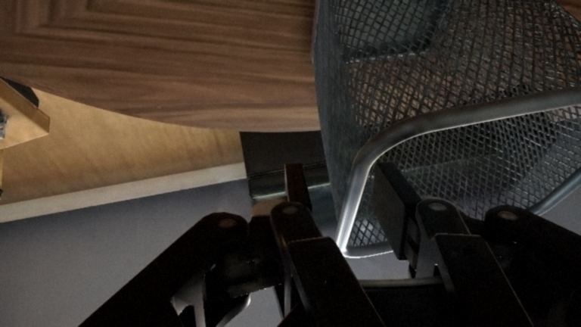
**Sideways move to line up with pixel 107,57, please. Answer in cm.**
left: 10.6 centimetres

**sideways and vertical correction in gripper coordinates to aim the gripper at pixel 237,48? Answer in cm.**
left: 4.2 centimetres and up: 4.5 centimetres

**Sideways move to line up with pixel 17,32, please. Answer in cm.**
left: 13.8 centimetres

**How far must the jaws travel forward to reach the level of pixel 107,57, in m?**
about 0.066 metres

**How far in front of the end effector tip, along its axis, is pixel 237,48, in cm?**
about 7.5 centimetres

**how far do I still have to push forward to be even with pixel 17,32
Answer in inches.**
about 2.0 inches

